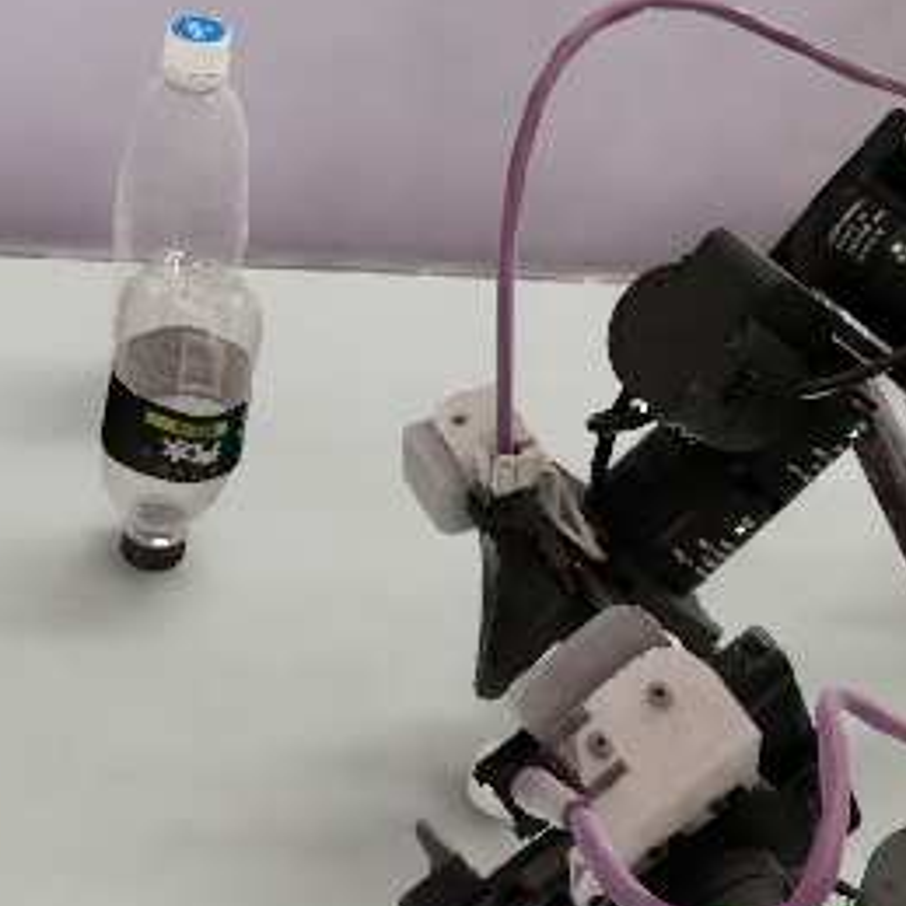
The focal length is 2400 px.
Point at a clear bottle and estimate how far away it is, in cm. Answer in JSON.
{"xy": [197, 316], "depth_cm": 101.1}
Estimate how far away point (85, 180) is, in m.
1.357
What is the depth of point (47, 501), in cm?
113.6
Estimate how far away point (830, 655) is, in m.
1.106
